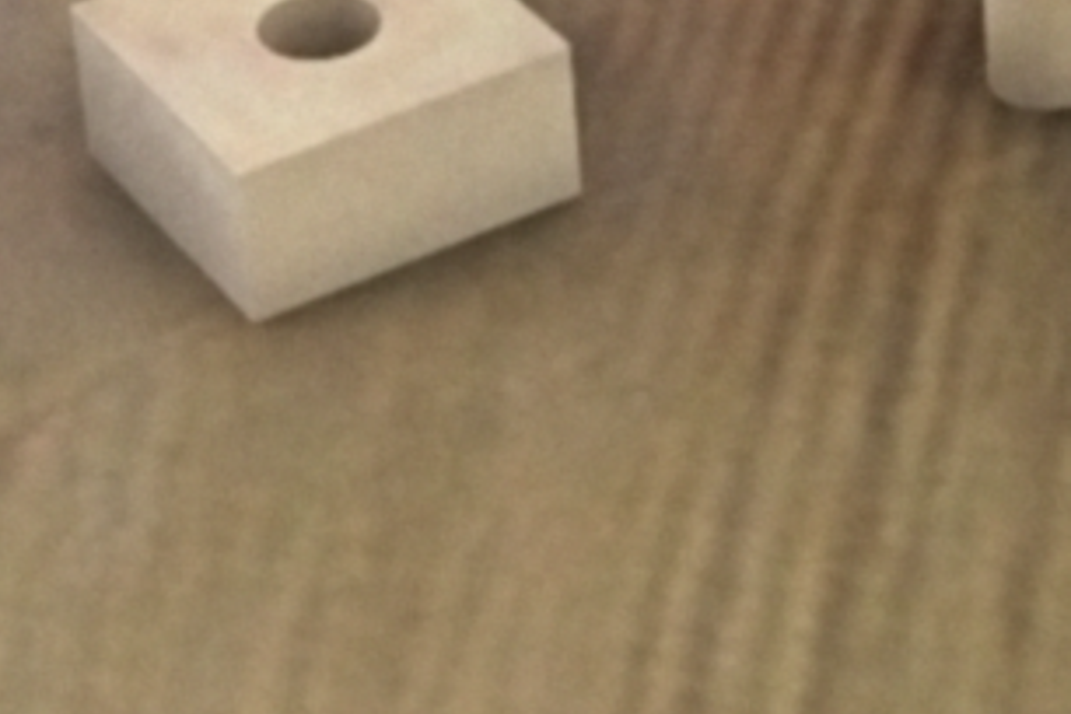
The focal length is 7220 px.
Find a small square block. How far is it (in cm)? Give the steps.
Position in the image: (337, 47)
Endpoints: (119, 181), (535, 17)
Apparent span = sqrt((535 - 119)^2 + (181 - 17)^2) = 447 px
True span ≈ 3.6 cm
Distance from the camera = focal length * true span / apparent span = 7220 * 3.6 / 447 = 58.1 cm
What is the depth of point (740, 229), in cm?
56.3
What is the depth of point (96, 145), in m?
0.579
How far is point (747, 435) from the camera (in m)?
0.541
